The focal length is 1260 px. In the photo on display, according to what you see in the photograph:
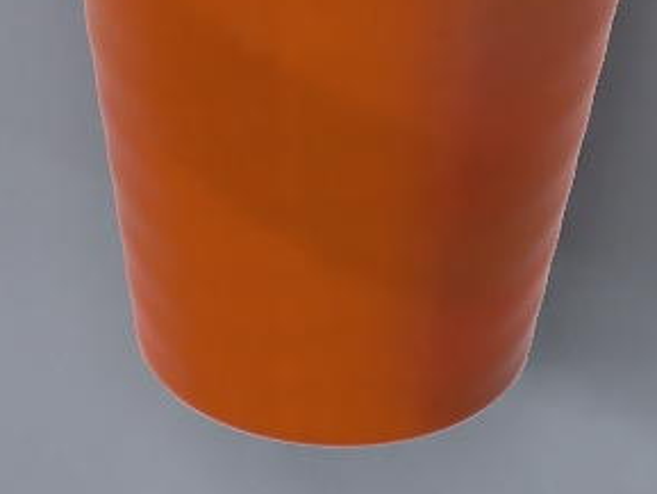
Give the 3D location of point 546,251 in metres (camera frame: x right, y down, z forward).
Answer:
(0.027, 0.001, 0.153)

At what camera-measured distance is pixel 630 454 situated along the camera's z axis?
210mm

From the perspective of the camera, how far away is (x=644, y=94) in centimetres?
18.6

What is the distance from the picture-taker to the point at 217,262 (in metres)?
0.14

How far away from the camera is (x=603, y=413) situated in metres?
0.21

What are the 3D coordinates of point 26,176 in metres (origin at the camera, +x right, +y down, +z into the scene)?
(-0.046, -0.011, 0.198)

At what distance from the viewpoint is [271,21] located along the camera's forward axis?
0.12 m

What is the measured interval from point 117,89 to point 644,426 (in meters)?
0.11

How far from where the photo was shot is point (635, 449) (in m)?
0.21

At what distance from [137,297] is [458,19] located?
0.06 metres

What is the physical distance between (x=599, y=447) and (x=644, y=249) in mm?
37

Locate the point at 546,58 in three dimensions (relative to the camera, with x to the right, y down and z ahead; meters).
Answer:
(0.023, -0.020, 0.131)

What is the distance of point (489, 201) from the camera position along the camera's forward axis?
0.14m

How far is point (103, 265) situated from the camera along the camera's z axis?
0.666ft

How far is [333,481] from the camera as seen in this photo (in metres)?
0.22

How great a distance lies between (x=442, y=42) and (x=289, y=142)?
0.062ft
